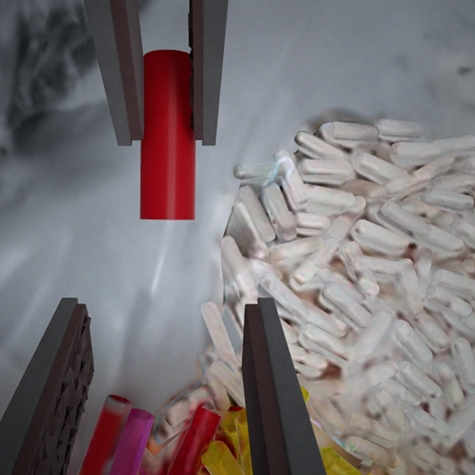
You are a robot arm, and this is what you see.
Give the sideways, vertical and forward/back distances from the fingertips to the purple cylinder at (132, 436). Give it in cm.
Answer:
Left: 2.6 cm, down: 12.9 cm, forward: 8.0 cm
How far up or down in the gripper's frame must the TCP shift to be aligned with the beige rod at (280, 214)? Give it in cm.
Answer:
Down: 4.1 cm
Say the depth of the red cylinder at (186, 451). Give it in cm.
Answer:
About 24.7 cm
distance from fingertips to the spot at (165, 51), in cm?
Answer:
About 7.2 cm
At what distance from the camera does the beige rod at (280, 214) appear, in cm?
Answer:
About 26.6 cm
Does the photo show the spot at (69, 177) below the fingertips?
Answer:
No
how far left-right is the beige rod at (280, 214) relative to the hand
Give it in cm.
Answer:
Right: 5.1 cm
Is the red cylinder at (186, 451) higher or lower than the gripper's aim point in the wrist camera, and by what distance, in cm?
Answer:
Down: 13.7 cm
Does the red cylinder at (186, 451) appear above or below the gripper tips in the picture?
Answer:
Below
